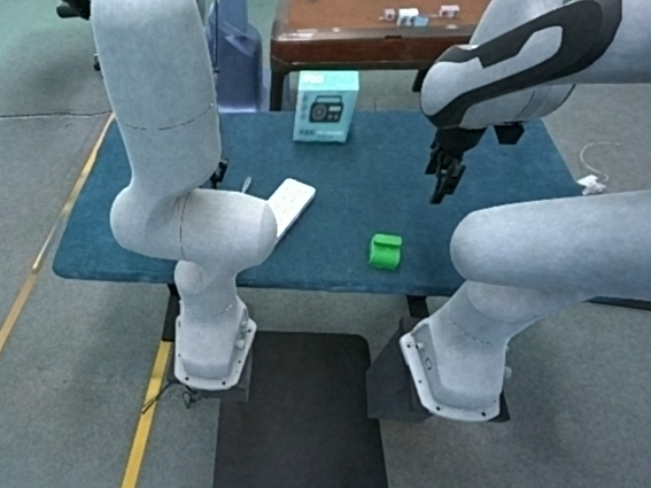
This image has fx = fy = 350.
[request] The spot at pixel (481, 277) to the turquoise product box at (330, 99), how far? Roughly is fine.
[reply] 81 centimeters
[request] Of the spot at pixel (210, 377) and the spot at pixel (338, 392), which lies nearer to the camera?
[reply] the spot at pixel (210, 377)
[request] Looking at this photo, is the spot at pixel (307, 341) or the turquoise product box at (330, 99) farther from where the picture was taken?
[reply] the spot at pixel (307, 341)
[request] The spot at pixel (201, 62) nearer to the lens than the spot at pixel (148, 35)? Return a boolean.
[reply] false
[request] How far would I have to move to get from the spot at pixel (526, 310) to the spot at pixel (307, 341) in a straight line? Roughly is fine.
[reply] 90 centimeters
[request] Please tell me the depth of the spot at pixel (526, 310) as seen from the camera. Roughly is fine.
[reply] 62 centimeters
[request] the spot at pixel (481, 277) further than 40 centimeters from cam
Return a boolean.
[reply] true
